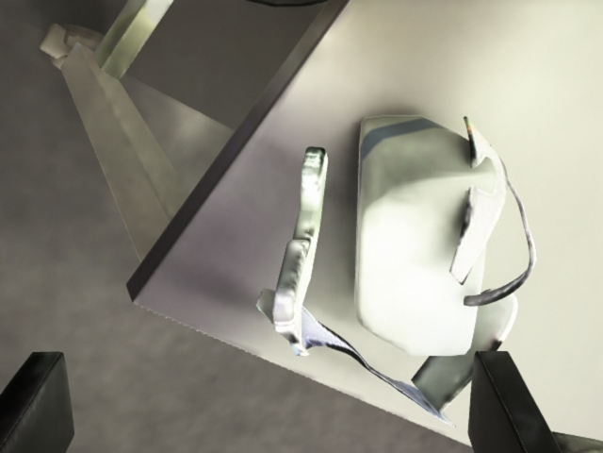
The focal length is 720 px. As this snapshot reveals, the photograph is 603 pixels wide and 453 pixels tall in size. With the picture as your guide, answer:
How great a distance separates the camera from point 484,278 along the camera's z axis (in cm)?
63.3

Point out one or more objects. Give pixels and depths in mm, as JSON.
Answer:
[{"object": "white vr headset", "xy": [399, 250], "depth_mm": 469}]

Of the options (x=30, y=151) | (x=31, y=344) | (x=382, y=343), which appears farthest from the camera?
(x=31, y=344)

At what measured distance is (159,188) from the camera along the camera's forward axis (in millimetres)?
621

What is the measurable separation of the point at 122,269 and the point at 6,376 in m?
0.29

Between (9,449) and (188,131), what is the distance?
3.819ft

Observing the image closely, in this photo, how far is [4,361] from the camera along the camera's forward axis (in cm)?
132.3

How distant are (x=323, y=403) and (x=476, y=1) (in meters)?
1.33

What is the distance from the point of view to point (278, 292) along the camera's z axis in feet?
1.34

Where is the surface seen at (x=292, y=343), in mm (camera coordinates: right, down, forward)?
(-5, 69, 423)

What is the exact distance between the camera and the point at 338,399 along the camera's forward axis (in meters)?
1.72

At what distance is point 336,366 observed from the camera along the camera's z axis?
2.004 feet

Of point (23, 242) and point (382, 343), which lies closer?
point (382, 343)

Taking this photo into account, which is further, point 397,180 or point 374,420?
point 374,420

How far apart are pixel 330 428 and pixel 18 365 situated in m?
0.76

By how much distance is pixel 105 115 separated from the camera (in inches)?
31.25

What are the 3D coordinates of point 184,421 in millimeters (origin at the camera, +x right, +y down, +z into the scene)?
(-254, 422, 1559)

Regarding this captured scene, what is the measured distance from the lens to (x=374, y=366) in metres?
0.63
